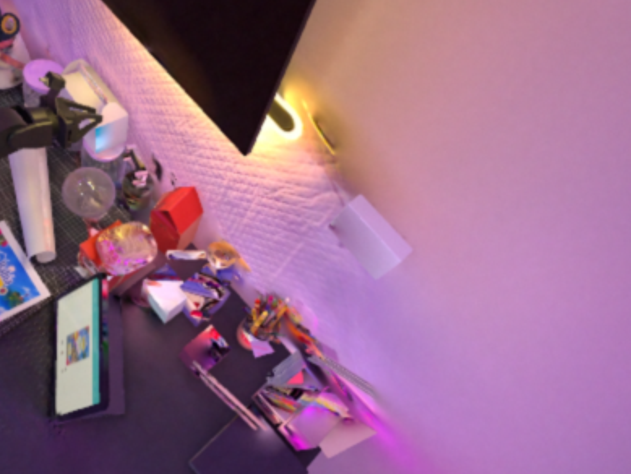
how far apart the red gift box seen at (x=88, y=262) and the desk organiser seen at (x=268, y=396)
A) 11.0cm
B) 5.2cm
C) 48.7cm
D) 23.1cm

C) 48.7cm

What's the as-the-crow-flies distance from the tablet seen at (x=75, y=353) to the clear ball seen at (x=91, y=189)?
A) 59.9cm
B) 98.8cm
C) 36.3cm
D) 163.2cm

C) 36.3cm

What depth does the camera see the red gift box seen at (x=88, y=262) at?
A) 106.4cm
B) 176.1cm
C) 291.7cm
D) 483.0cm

A) 106.4cm

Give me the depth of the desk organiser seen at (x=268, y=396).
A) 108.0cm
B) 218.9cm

A) 108.0cm

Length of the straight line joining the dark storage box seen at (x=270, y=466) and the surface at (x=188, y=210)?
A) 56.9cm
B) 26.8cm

A) 56.9cm

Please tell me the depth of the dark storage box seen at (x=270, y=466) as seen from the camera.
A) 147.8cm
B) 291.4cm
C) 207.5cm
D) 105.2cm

D) 105.2cm

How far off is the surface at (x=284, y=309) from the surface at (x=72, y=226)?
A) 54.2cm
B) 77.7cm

A) 54.2cm

